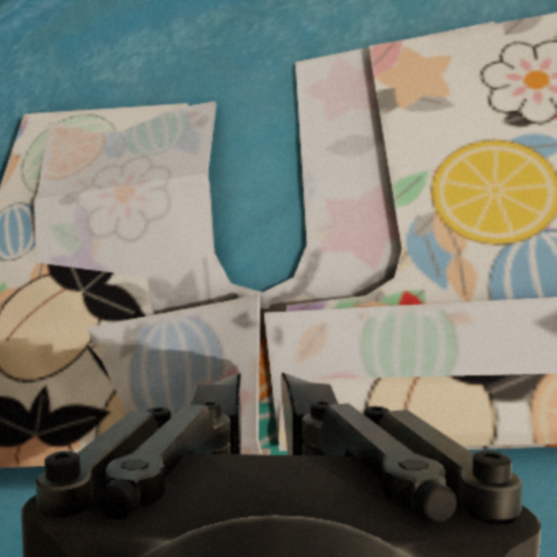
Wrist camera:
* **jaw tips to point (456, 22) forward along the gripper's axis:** 11.4 cm
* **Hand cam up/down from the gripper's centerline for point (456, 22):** up
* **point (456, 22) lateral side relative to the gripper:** right
